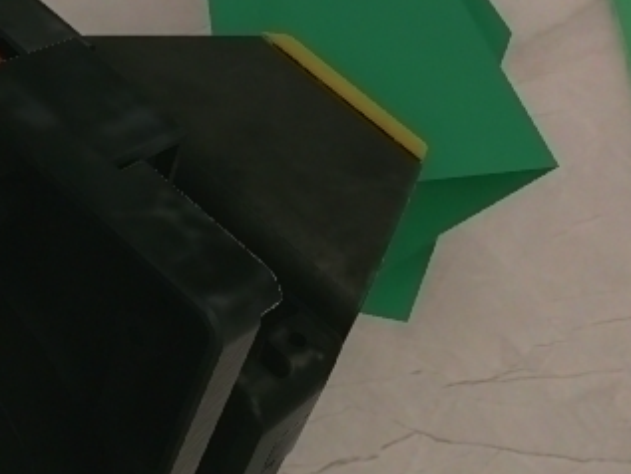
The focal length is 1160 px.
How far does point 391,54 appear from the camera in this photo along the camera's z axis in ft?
0.829

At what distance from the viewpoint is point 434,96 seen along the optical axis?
0.809 feet

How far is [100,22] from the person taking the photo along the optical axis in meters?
0.399

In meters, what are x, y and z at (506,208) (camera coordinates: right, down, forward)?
(0.058, -0.009, 0.345)

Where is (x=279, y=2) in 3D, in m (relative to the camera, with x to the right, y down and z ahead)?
(-0.008, -0.051, 0.254)

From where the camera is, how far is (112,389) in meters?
0.132

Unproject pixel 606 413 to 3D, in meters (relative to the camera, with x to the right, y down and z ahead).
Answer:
(0.078, 0.048, 0.307)

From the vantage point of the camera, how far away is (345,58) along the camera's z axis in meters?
0.246

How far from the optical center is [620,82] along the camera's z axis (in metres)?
0.368

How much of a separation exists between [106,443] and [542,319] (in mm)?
207

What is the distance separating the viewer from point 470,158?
23.5 cm

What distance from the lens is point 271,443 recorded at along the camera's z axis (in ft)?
0.501

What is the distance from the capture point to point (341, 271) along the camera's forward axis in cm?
15.9
